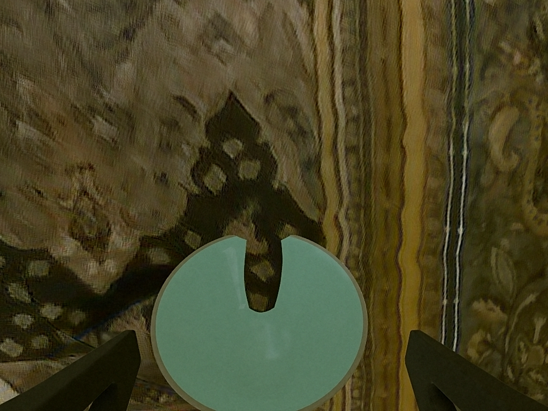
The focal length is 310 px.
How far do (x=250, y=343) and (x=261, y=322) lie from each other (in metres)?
0.012

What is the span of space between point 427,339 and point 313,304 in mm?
63

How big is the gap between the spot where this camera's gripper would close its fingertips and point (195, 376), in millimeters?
36

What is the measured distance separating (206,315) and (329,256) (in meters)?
0.064

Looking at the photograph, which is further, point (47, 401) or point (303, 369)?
point (303, 369)

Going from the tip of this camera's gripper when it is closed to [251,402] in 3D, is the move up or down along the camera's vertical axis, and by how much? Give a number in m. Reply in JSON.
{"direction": "down", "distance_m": 0.031}

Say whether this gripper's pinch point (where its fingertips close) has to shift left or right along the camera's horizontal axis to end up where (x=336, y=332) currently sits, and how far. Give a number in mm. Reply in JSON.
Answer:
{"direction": "right", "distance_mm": 27}

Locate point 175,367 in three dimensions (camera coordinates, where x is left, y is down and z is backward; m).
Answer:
(0.034, 0.056, -0.105)

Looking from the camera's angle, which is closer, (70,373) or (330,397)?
(70,373)

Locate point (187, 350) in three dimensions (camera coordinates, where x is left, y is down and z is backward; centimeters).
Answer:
(3.5, 5.8, -12.3)

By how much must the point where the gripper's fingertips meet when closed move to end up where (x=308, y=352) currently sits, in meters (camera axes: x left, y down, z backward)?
(-0.016, 0.022, -0.041)

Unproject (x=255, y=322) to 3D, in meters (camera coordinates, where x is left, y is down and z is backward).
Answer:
(0.010, 0.061, -0.161)

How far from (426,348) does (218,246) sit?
0.095m

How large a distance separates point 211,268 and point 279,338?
5.1 centimetres

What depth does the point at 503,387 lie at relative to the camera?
67 mm

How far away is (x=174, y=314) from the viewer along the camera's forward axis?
0.126 m

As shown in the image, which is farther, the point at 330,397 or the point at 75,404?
the point at 330,397

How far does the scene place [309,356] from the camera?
5.54 inches

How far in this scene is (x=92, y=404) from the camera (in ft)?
0.281

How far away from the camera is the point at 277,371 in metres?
0.144

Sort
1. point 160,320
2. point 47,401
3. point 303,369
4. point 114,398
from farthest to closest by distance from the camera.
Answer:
point 303,369
point 160,320
point 114,398
point 47,401

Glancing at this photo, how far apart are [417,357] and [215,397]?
69 millimetres

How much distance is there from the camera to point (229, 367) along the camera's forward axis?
14.3 cm

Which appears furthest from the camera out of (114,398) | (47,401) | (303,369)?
(303,369)

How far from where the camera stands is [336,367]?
0.110 meters

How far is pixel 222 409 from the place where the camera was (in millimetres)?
93

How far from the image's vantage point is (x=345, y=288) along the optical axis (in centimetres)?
13.2
